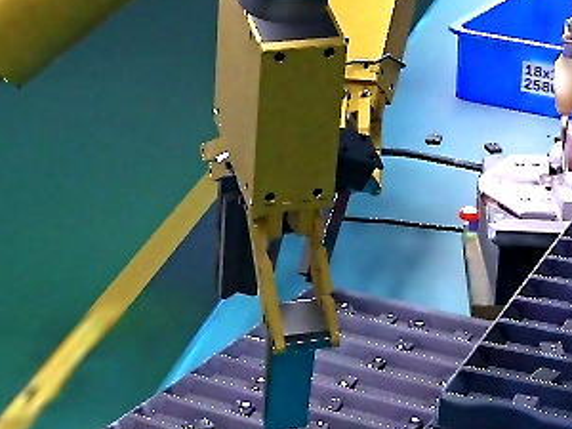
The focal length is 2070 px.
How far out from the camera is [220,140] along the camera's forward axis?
105.6 centimetres

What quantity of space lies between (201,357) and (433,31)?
34.52 inches

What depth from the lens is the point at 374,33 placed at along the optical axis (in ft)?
4.82

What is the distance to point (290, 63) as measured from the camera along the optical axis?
926 millimetres

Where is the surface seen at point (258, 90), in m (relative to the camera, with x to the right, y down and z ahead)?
(-0.012, -0.056, 0.932)

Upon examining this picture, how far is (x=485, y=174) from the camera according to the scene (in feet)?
5.05

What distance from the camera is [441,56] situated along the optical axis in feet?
6.97

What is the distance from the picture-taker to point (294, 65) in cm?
92.7

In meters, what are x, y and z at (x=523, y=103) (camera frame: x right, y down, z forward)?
(0.225, -0.105, 1.956)

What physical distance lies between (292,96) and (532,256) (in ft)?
1.83

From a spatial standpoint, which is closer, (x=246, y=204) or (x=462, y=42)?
(x=246, y=204)

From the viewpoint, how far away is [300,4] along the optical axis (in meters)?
0.93

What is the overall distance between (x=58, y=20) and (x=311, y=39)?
0.450 ft

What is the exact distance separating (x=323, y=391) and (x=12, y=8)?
56.2 centimetres

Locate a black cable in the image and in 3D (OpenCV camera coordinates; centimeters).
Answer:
(477, 168), at (15.5, -3.7, 167.0)

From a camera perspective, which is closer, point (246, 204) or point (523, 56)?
point (246, 204)

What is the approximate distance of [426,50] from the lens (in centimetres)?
214.3
